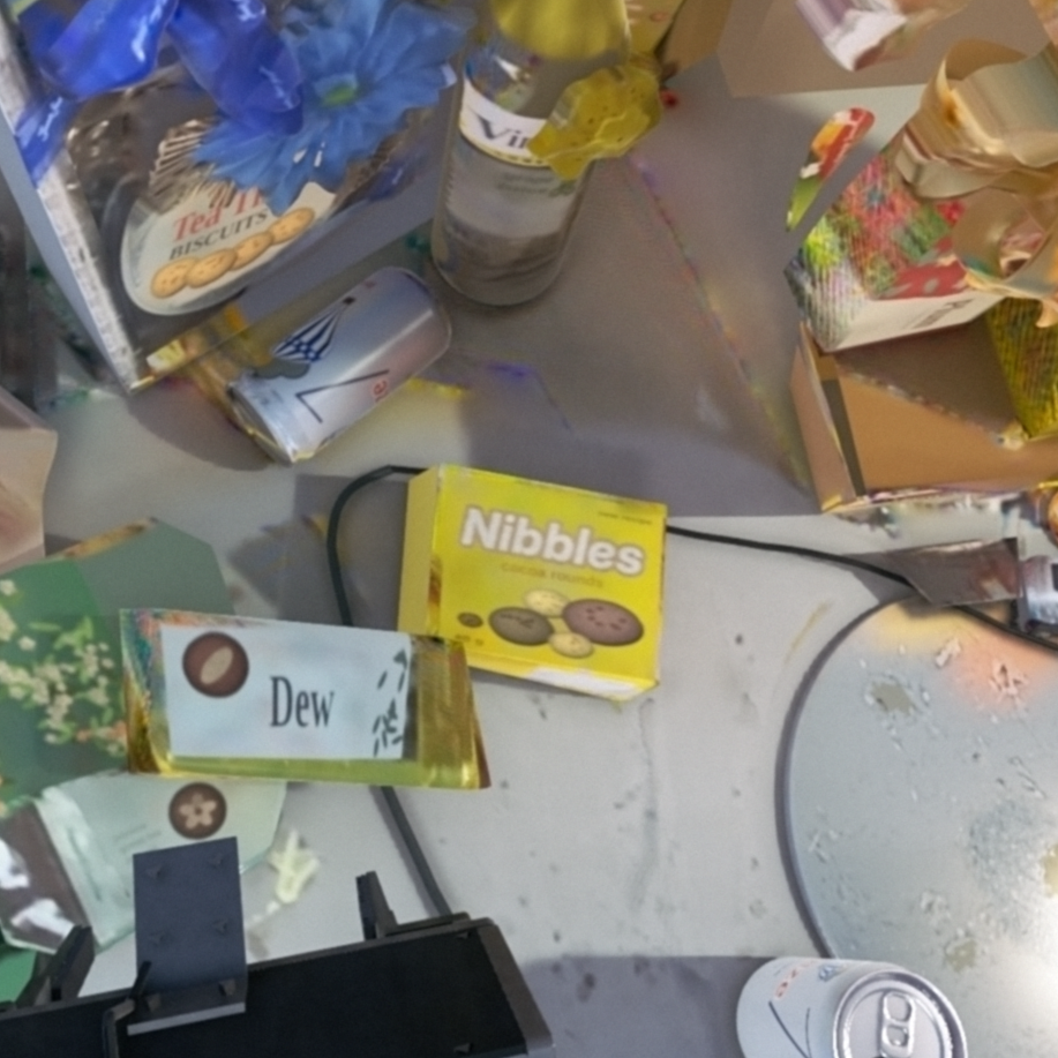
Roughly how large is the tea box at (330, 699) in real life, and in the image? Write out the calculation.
True size ≈ 14.7 cm
Endpoints: (124, 692), (475, 705)
Apparent size = √((475 - 124)² + (705 - 692)²) = 351 px
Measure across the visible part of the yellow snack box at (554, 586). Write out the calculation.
True size ≈ 13.5 cm
Endpoints: (402, 558), (662, 606)
Apparent size = √((662 - 402)² + (606 - 558)²) = 264 px
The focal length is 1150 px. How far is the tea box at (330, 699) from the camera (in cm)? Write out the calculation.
Distance from the camera = focal length · true size / apparent size = 1150 · 14.7 / 351 = 48.2 cm
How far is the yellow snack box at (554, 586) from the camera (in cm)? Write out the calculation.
Distance from the camera = focal length · true size / apparent size = 1150 · 13.5 / 264 = 58.8 cm
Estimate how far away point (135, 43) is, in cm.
38.6
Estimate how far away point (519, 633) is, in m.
0.539
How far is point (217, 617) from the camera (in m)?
0.482
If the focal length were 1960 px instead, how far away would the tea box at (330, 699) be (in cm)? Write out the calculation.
Distance from the camera = focal length · true size / apparent size = 1960 · 14.7 / 351 = 82.1 cm
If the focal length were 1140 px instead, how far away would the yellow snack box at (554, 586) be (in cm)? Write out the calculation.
Distance from the camera = focal length · true size / apparent size = 1140 · 13.5 / 264 = 58.3 cm
